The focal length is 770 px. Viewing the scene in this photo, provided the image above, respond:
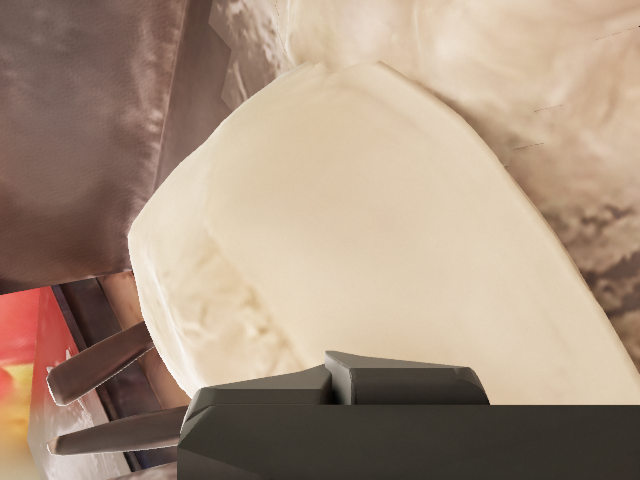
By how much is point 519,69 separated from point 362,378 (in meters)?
0.175

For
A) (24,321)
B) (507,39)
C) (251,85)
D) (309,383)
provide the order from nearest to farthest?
(309,383), (507,39), (251,85), (24,321)

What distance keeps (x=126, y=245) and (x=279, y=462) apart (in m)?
0.532

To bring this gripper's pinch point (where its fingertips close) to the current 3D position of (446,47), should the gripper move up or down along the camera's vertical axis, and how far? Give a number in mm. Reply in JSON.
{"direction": "up", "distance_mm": 97}

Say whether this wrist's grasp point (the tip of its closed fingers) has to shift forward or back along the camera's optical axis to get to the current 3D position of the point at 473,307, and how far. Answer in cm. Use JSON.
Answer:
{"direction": "forward", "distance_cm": 8.5}

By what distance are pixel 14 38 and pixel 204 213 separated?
0.222m

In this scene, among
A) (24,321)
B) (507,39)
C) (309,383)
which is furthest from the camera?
(24,321)

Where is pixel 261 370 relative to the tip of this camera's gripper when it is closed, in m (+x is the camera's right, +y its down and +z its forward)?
(-0.024, 0.014, 0.102)

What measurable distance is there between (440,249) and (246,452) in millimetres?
185

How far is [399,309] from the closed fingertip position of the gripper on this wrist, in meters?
0.095

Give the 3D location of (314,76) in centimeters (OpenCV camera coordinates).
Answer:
(-0.2, -7.0, 32.9)

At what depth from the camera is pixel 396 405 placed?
10.8cm

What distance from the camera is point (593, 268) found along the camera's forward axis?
265 millimetres

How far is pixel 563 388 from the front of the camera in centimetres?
26.4

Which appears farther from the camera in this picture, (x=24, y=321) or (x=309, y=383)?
(x=24, y=321)

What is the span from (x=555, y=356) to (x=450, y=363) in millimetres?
37

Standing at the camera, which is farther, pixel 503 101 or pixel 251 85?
pixel 251 85

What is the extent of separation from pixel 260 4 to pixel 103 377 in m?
0.312

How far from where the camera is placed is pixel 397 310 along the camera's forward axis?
0.917 feet

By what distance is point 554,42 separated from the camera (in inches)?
9.81

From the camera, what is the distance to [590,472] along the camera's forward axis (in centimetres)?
9.4

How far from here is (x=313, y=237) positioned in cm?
28.5

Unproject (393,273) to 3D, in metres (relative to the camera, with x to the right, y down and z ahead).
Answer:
(0.027, 0.012, 0.279)

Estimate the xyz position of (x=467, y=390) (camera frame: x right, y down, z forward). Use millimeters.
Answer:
(21, 22, 110)

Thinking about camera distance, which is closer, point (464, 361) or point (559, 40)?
point (559, 40)

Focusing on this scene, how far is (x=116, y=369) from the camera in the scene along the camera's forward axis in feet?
1.931

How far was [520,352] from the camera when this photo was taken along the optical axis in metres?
0.265
